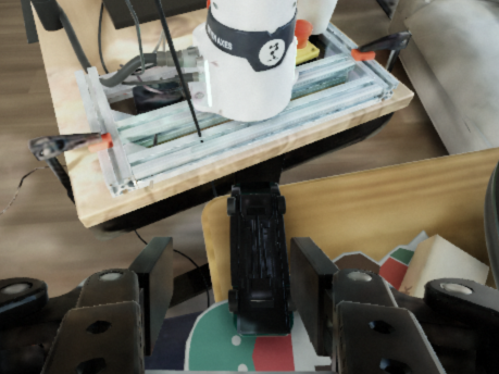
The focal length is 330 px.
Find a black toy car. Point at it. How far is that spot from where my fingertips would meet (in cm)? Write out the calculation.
Where the fingertips would meet: at (231, 262), depth ≈ 12.3 cm
Black toy car: at (256, 216), depth ≈ 15.2 cm
Ahead = object depth - fingertip depth = 15.2 - 12.3 = 2.9 cm
Right of the fingertips ≈ 1.2 cm
Down from the fingertips ≈ -1.3 cm
Straight-line distance = √(ahead² + right² + down²) = √(2.9² + 1.2² + (-1.3)²) = 3.4 cm
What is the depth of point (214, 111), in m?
0.515
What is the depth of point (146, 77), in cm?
58.4
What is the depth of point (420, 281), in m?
0.134
